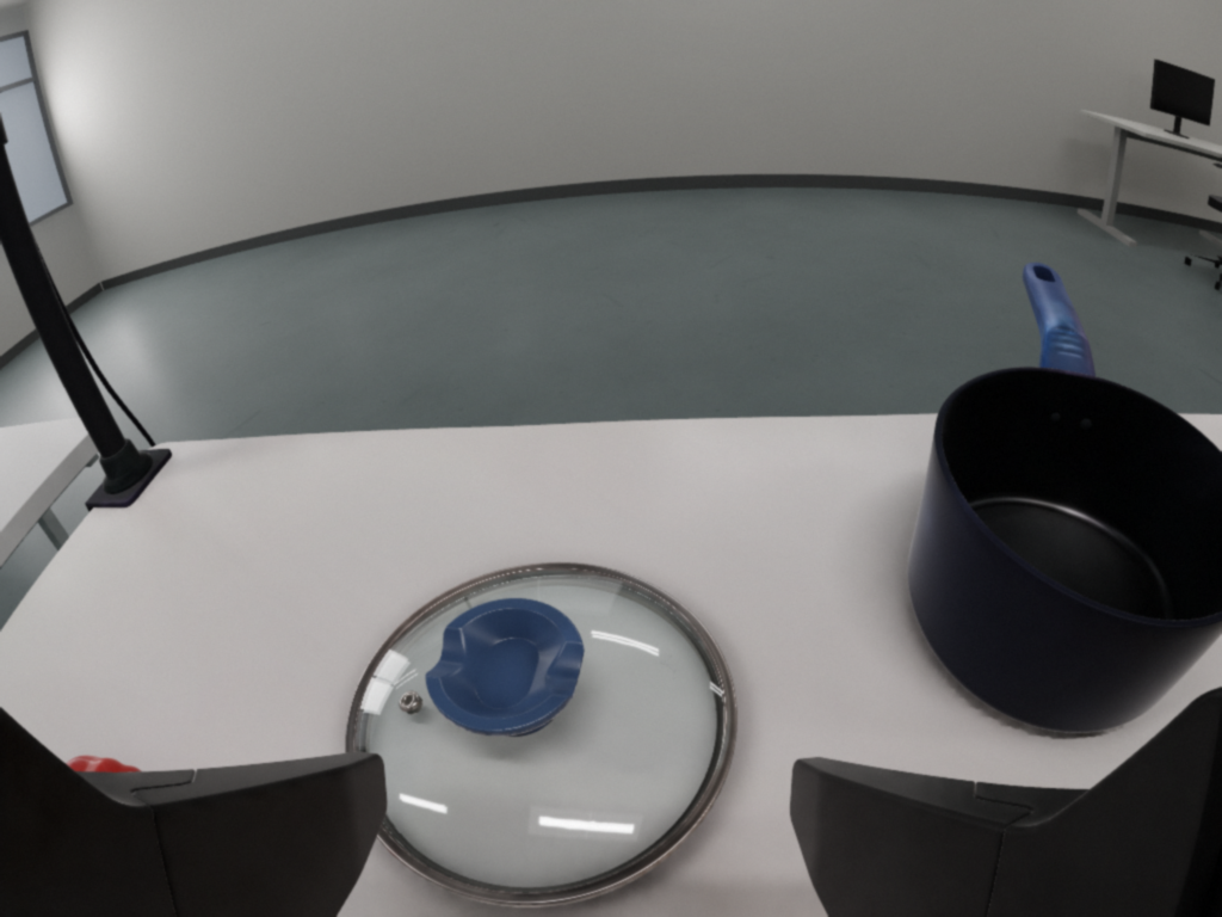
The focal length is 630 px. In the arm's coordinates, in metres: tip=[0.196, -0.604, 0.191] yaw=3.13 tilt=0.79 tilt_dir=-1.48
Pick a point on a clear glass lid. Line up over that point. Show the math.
Clear glass lid: pixel (608, 693)
Spot straight below the gripper: below the image
Error right in the image: about -0.009 m
Error up in the image: about 0.095 m
Image right, in the arm's axes = (cos(yaw), sin(yaw)) = (cos(3.13), sin(3.13)) = (-1.000, 0.012)
Image up, in the arm's axes = (-sin(yaw), cos(yaw)) = (-0.012, -1.000)
Move = error right * image right + error up * image up = -0.009 * (-1.000, 0.012) + 0.095 * (-0.012, -1.000) = (0.008, -0.095) m
Goal = tip + move = (0.196, -0.604) + (0.008, -0.095) = (0.204, -0.699) m
Length of the move = sqrt(0.008^2 + (-0.095)^2) = 0.095 m
Already lined up (within 0.02 m)? 0.095 >= 0.02, so no
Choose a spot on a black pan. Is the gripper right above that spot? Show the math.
Black pan: pixel (1068, 481)
Spot straight below the gripper: below the image
Error right in the image: about 0.259 m
Error up in the image: about 0.192 m
Image right, in the arm's axes = (cos(yaw), sin(yaw)) = (cos(3.13), sin(3.13)) = (-1.000, 0.012)
Image up, in the arm's axes = (-sin(yaw), cos(yaw)) = (-0.012, -1.000)
Move = error right * image right + error up * image up = 0.259 * (-1.000, 0.012) + 0.192 * (-0.012, -1.000) = (-0.261, -0.189) m
Goal = tip + move = (0.196, -0.604) + (-0.261, -0.189) = (-0.065, -0.793) m
Length of the move = sqrt((-0.261)^2 + (-0.189)^2) = 0.322 m
Lined up (within 0.02 m)? 0.322 >= 0.02, so no
